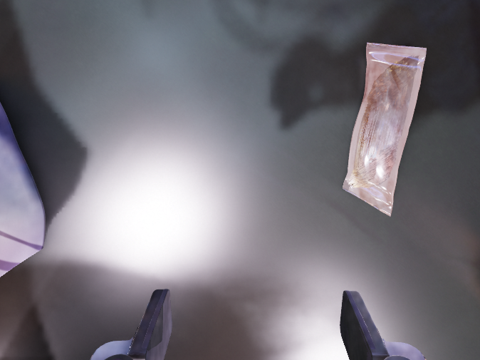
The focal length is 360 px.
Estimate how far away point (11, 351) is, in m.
0.35
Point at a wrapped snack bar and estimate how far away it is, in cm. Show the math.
Position in the image: (389, 105)
Opposite edges: (370, 204), (396, 45)
Size in pixels = √((396 - 370)² + (204 - 45)²) = 161 px
True size ≈ 12.5 cm
Depth = focal length × true size / size in pixels = 360 × 12.5 / 161 = 28.0 cm
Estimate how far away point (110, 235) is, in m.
0.32
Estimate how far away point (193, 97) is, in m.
0.29
